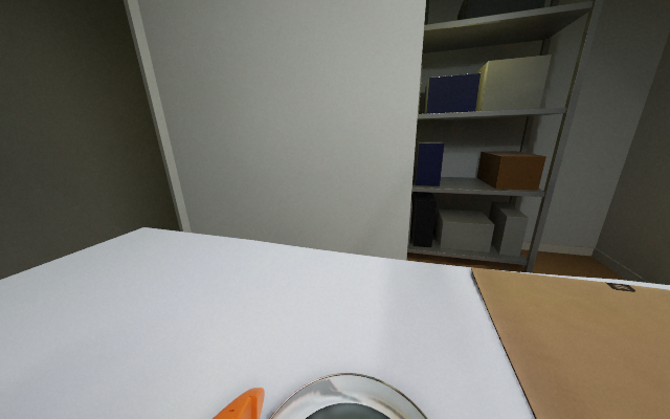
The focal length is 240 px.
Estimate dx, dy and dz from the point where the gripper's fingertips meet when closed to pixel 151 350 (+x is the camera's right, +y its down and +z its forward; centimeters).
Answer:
(-10.1, 1.6, 5.5)

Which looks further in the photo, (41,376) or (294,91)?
(294,91)

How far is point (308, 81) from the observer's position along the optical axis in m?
0.624

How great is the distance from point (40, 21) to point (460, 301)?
6.632ft

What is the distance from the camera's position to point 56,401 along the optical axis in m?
0.121

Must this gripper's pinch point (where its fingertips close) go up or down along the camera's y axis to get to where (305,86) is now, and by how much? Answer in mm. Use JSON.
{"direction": "up", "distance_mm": 398}

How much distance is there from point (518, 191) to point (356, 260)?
1.465 metres

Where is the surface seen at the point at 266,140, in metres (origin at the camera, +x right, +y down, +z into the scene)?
(-0.201, -0.201, 0.696)

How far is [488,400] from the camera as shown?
11.6cm

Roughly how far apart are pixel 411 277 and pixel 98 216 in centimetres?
187.8

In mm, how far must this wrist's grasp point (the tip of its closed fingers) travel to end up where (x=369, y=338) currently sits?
70

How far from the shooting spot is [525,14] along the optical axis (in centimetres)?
108.5

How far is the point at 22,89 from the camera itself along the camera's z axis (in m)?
1.093

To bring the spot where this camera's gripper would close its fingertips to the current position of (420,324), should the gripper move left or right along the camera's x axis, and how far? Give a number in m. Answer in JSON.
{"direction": "right", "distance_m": 0.072}

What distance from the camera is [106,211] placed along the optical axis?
1.430 metres

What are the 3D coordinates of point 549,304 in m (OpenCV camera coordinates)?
(0.157, 0.069, 0.174)

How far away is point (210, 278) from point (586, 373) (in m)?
0.268

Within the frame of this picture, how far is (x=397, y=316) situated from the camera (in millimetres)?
170

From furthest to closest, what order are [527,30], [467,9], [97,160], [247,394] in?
1. [97,160]
2. [527,30]
3. [467,9]
4. [247,394]

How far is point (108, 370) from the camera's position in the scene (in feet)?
0.448

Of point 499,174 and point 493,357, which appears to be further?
point 499,174

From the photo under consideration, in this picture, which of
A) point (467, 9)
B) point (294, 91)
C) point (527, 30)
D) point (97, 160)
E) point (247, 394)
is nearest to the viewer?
point (247, 394)

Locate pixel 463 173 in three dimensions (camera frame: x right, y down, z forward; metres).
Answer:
(0.937, -0.264, 1.735)

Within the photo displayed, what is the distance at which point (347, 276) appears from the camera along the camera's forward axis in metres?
0.219

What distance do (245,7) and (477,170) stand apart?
168.2 centimetres

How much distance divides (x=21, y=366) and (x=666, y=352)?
37.5cm
